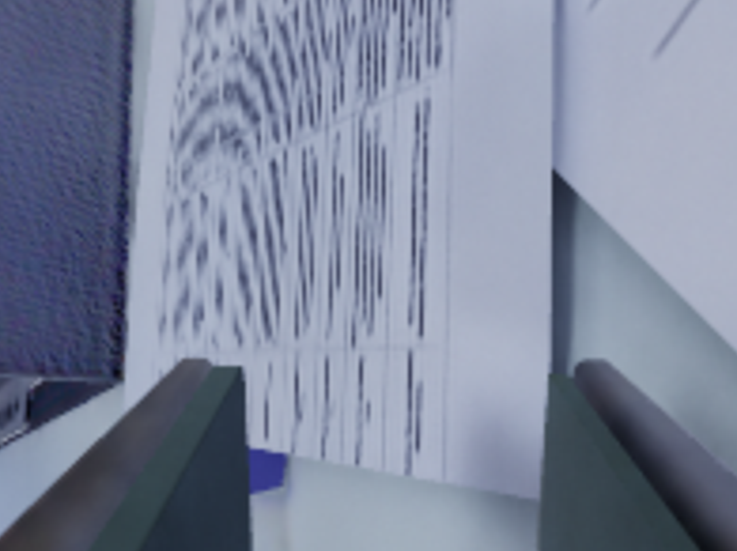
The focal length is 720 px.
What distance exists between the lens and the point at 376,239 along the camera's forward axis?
160 mm

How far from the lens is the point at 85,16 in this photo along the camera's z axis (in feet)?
1.130

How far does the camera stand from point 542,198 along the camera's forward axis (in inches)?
4.81

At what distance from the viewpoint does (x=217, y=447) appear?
61mm

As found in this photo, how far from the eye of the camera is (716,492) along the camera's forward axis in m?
0.046

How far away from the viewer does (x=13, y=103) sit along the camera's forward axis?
310 mm

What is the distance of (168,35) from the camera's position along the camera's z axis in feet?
0.973

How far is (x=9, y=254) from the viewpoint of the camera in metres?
0.290

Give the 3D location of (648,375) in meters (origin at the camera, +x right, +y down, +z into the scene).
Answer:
(0.045, 0.016, 0.113)

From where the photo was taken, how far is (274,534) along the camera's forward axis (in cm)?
19.3
